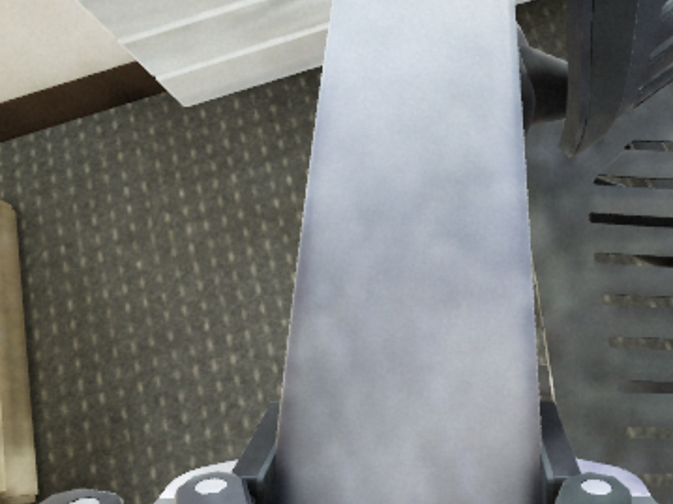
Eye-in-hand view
Query: what depth is pixel (666, 229) at
Result: About 42.0 cm
Query: Depth of pixel (143, 143) from the viewer?
Result: About 106.0 cm
Query: Is pixel (557, 6) less than 190 cm from the camera? (Y/N)
Result: Y
Query: Pixel (27, 208) — depth?
Result: About 107.8 cm
Query: How far is pixel (132, 385) from me, looking through this camera?
Result: About 97.1 cm
Query: Depth difference? pixel (180, 272) vs. pixel (478, 302).
Result: About 84.9 cm
